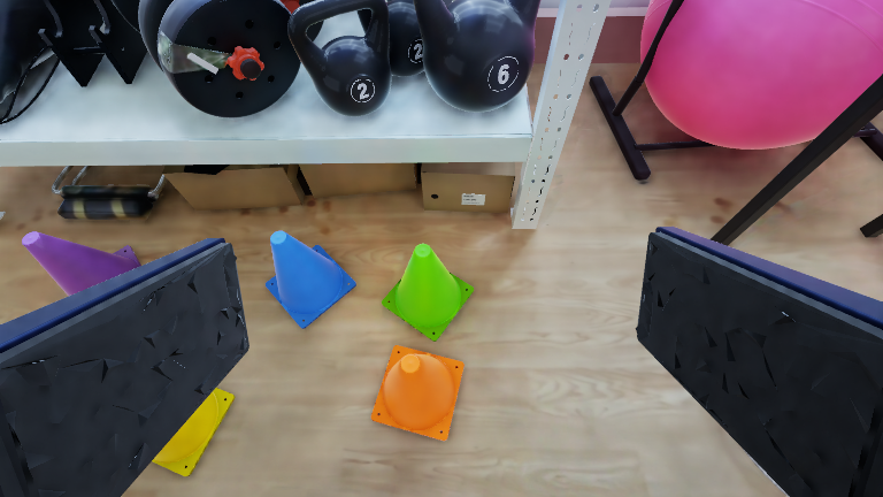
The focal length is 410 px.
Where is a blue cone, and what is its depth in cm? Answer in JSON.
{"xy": [315, 290], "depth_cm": 72.3}
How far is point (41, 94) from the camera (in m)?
0.700
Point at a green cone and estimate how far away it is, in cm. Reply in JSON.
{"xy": [436, 305], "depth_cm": 69.9}
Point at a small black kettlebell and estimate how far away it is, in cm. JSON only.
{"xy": [359, 60], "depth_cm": 59.1}
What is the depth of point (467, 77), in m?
0.577
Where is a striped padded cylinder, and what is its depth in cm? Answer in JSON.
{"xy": [87, 201], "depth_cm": 86.5}
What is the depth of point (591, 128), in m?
0.988
